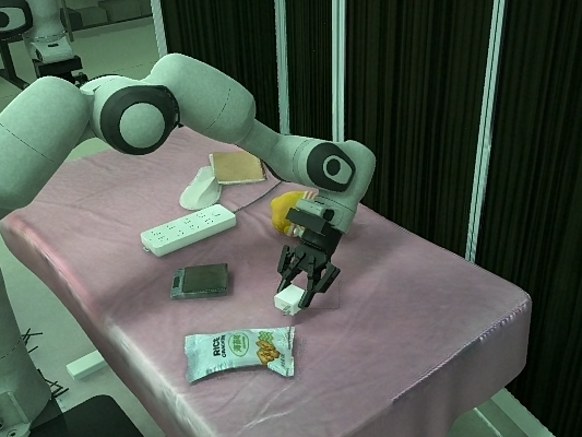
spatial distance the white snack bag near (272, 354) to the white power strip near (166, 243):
48 cm
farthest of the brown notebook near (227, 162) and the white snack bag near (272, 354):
the brown notebook
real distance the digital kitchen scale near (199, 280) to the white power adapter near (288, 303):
25 cm
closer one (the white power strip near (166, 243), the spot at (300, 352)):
the spot at (300, 352)
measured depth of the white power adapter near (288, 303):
122 cm
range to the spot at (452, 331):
121 cm
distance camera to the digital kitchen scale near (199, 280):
137 cm
